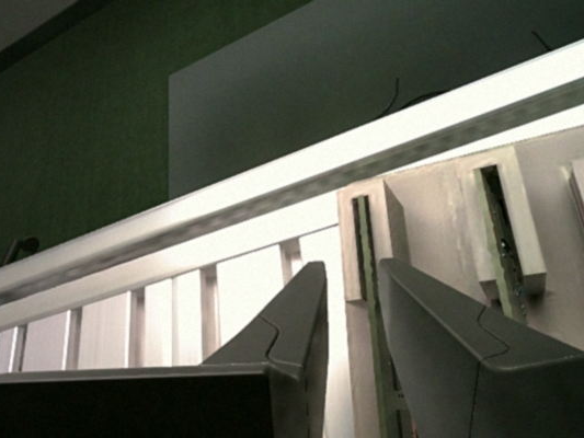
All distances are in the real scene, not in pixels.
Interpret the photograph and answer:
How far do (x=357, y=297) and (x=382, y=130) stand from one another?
0.08 m

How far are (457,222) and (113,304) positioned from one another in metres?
0.16

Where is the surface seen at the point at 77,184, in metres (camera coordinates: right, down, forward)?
(-0.806, -0.129, 1.701)

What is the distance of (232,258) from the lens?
0.19 m

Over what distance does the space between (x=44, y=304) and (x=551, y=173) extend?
238 millimetres

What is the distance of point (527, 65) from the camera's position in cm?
15.6

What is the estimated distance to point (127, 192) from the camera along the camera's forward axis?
154.9 centimetres

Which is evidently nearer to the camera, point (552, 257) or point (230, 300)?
point (552, 257)

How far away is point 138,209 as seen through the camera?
1492mm

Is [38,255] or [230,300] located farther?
[38,255]

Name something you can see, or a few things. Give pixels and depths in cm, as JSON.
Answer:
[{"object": "memory stick", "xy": [503, 276], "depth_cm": 10.2}]

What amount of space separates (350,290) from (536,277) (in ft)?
0.15

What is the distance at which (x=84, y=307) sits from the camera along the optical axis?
8.70 inches

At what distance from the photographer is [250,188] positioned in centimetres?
19.7

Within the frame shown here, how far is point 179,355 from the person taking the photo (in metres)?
0.18

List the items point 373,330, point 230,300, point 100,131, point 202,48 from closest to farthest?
point 373,330
point 230,300
point 202,48
point 100,131

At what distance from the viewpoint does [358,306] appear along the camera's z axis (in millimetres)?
131

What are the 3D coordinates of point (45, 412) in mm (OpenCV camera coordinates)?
(-20, 16, 37)
